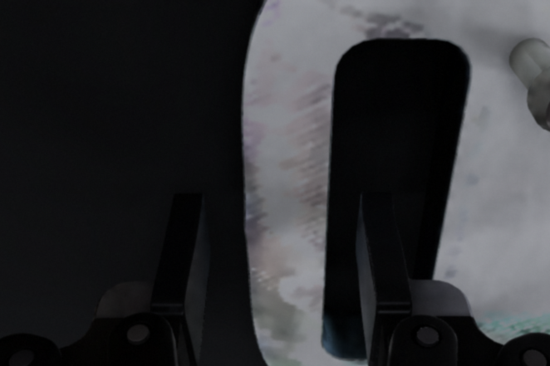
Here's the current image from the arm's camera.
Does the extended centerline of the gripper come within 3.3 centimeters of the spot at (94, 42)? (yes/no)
No.

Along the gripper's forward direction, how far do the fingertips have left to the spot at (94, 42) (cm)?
Looks like 1.9 centimeters.

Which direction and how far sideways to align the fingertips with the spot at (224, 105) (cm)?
Should be 1.5 centimeters to the left.

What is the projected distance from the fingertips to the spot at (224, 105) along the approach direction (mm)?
17 millimeters.

